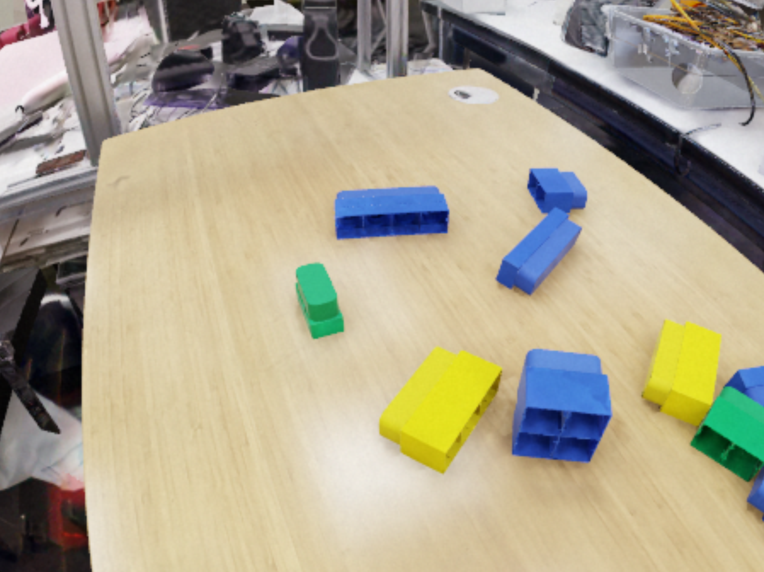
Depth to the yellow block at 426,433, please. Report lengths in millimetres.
393
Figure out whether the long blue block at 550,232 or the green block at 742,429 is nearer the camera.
green block
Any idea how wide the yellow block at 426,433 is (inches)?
2.5
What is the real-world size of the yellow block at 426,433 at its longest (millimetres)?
99
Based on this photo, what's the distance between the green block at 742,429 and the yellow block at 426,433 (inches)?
10.2
